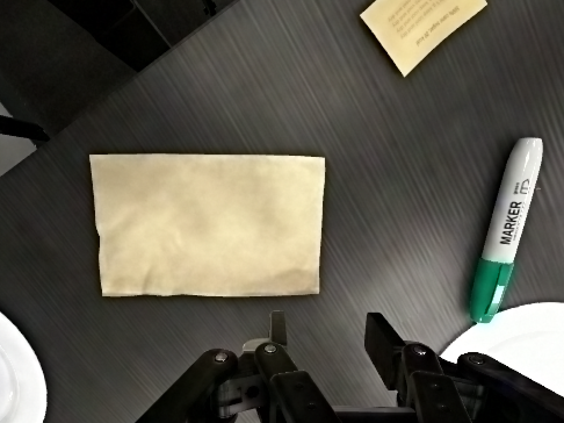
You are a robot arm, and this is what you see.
The camera sees the brown napkin seen at (267, 227) at a depth of 9 inches.
Taking its longest dimension, the brown napkin seen at (267, 227) measures about 6 inches.
Measured across, the brown napkin seen at (267, 227) comes to 4 inches.
In real life, the green marker seen at (496, 246) is about 3 inches long.
